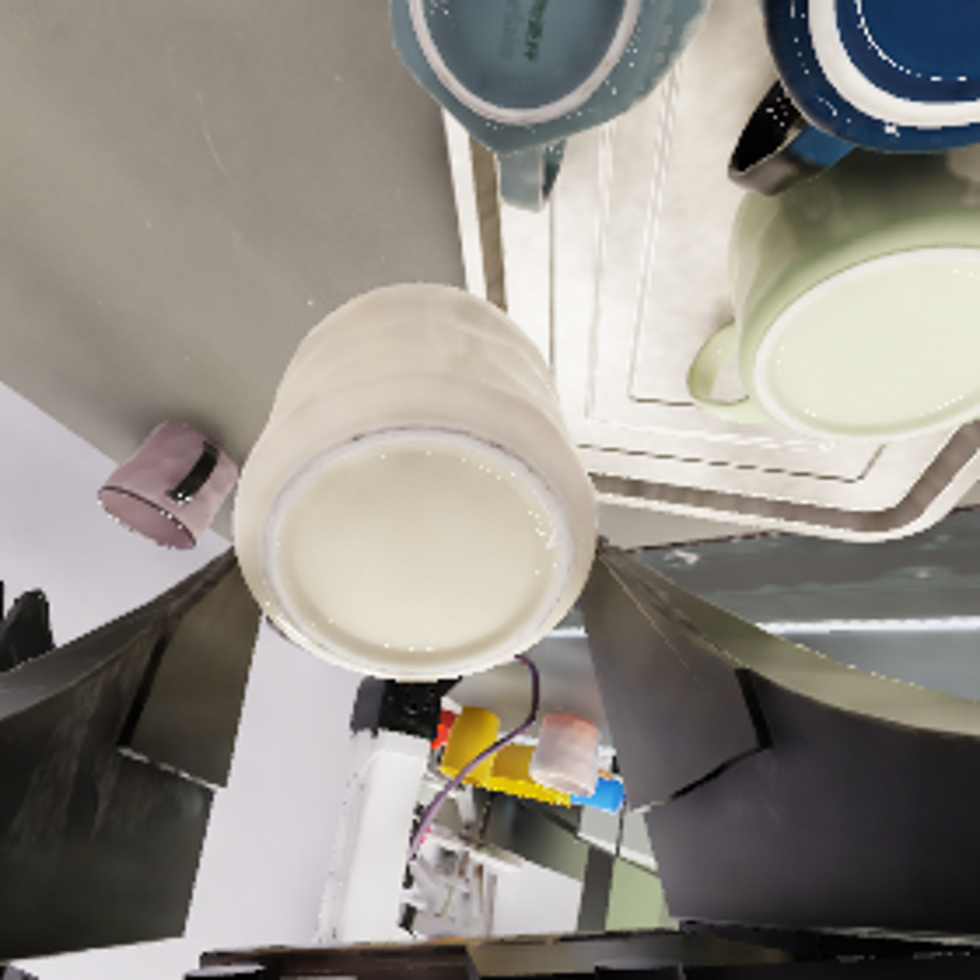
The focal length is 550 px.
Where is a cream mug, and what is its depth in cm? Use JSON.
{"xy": [425, 446], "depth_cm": 10.6}
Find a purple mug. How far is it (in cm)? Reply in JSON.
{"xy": [173, 495], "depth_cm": 43.6}
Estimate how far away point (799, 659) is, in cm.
7.6
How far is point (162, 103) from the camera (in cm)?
26.9
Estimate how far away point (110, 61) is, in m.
0.261
